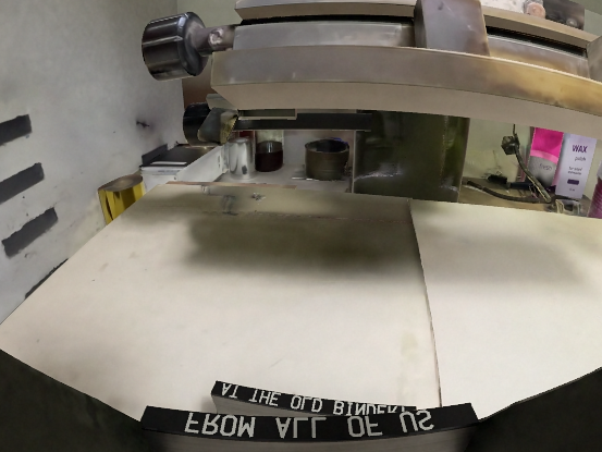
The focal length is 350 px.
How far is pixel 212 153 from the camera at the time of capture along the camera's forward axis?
64.8 cm

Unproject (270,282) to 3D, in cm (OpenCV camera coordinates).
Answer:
(-1.8, 3.3, 20.0)

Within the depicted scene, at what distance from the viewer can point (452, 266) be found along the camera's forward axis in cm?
20.7

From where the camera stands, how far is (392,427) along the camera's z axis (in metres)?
0.058

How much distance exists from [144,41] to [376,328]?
0.581ft

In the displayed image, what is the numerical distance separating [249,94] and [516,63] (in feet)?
0.323

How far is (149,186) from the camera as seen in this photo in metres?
0.551

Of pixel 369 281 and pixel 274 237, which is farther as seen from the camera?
pixel 274 237

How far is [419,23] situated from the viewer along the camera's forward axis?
4.24 inches

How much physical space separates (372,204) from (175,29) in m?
0.212

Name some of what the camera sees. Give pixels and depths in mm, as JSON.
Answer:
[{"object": "long metal fixture", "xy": [305, 55], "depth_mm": 107}, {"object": "silver cylinder", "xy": [241, 146], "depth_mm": 666}, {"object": "dark tape roll", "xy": [318, 167], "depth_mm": 647}, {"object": "jar", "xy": [262, 162], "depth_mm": 693}]

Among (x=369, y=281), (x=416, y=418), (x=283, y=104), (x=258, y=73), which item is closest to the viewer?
(x=416, y=418)

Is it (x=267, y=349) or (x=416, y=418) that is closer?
(x=416, y=418)

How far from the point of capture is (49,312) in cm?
17.0

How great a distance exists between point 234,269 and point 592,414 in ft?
0.655

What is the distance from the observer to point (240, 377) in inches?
5.53

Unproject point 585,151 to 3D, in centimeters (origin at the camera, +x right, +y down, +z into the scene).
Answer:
(59.6, -16.0, 54.9)

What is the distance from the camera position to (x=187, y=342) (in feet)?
0.517
